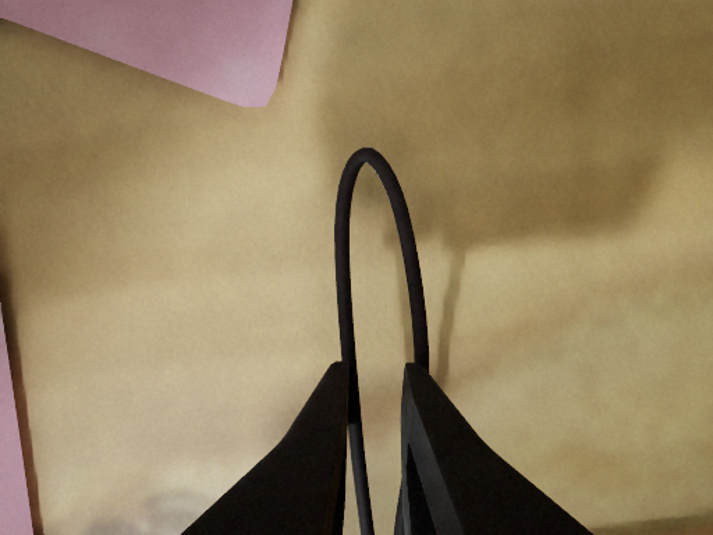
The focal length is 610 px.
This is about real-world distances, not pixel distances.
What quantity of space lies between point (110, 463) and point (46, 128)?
8.3cm

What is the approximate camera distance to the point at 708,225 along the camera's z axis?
0.466ft

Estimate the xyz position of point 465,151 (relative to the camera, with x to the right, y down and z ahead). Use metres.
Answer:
(0.025, -0.027, 0.139)

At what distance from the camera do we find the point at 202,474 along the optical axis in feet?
0.507

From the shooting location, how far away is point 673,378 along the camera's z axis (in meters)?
0.149

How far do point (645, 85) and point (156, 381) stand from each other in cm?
13.4

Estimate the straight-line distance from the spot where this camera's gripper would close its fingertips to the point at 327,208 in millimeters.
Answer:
45

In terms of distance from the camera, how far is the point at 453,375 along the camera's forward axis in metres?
0.149

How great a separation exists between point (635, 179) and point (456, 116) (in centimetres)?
4.4

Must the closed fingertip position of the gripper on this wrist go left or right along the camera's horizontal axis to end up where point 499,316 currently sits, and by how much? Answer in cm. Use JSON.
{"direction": "right", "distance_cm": 3.1}

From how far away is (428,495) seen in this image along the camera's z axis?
0.270 feet

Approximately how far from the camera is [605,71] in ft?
0.445

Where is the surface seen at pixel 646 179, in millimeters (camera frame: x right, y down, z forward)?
(67, -20, 140)

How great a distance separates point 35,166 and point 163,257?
0.035 m

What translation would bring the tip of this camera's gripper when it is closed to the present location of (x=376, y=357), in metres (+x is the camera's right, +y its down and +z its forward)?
(0.001, -0.001, 0.031)

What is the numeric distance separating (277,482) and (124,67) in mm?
105

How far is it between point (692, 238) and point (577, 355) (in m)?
0.038

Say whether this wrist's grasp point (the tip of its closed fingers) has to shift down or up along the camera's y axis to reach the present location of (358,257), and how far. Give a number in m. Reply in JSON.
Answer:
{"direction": "up", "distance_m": 0.025}

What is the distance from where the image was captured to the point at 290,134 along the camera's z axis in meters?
0.139

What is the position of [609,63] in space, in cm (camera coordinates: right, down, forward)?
(5.6, -4.5, 13.5)

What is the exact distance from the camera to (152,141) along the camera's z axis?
139 mm

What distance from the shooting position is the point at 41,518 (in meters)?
0.157
